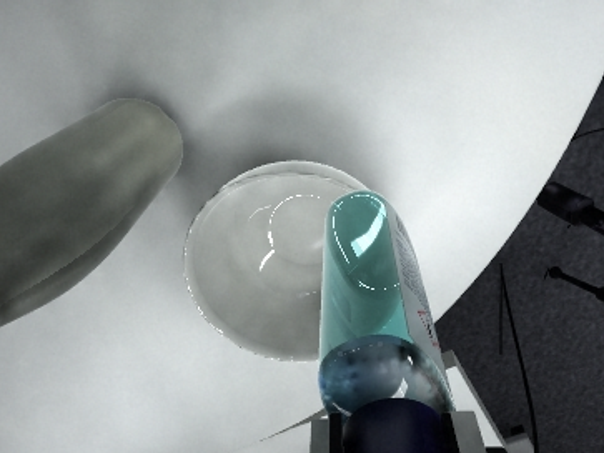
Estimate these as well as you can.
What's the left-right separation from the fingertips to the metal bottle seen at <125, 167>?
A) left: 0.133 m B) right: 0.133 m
A)
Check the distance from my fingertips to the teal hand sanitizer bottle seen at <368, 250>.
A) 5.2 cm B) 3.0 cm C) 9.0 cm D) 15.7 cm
A)
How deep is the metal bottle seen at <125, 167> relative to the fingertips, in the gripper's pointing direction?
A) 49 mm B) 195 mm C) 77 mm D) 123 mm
B)
